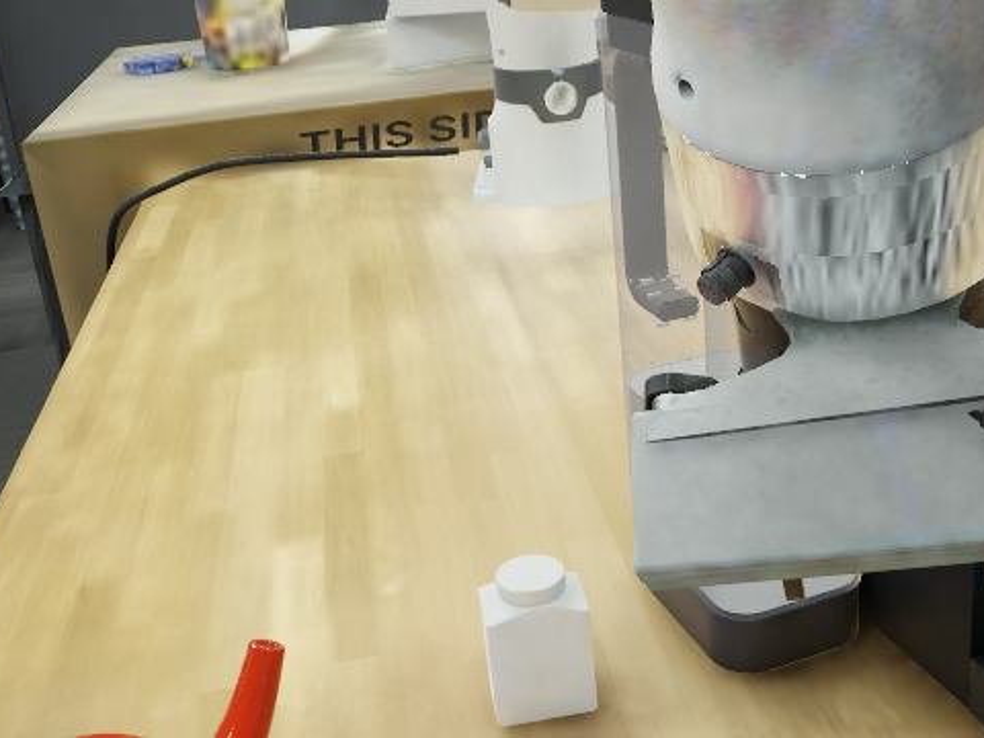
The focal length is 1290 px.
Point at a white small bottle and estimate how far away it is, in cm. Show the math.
Pixel: (529, 640)
Endpoints: (486, 656), (592, 641)
Apparent size = sqrt((592 - 486)^2 + (656 - 641)^2) = 107 px
Real size: about 4.7 cm
Distance from the camera = focal length * real size / apparent size = 1290 * 4.7 / 107 = 56.7 cm
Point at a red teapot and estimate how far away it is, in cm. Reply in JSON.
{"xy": [238, 720], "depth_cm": 46.4}
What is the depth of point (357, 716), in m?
0.589
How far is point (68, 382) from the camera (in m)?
0.995
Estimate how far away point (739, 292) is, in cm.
30.1
